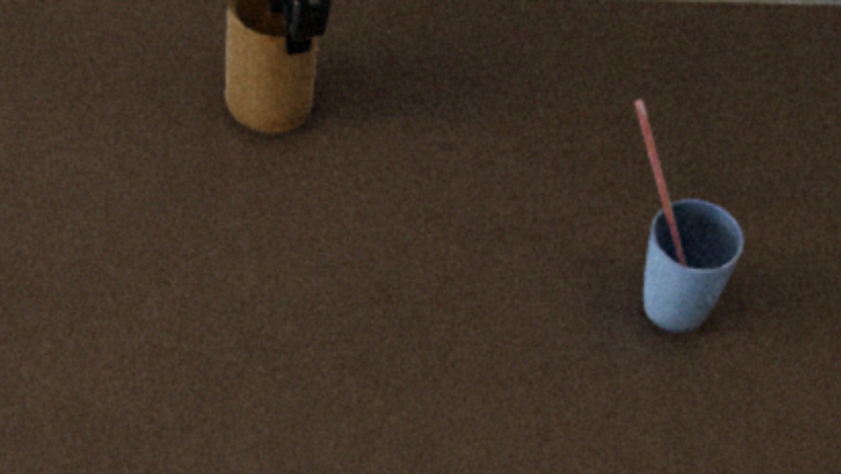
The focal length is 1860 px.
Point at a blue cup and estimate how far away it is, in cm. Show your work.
Pixel: (704, 255)
Opposite edges: (657, 326), (711, 203)
Size in the image = sqrt((711 - 657)^2 + (326 - 203)^2) = 134 px
True size ≈ 12.0 cm
Distance = focal length * true size / size in the image = 1860 * 12.0 / 134 = 166.6 cm
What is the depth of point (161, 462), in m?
1.488
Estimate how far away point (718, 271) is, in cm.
154.6
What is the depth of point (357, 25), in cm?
181.4
